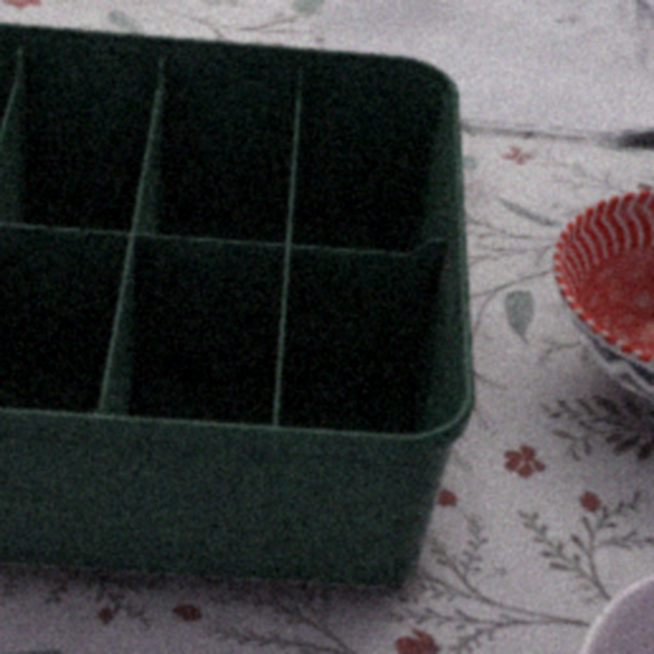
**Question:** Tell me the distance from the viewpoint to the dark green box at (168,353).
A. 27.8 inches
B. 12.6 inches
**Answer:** A

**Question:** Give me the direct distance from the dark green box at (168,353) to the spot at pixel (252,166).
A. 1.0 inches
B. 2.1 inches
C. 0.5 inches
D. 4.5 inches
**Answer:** D

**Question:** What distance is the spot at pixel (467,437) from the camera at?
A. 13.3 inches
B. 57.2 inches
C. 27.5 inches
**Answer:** C

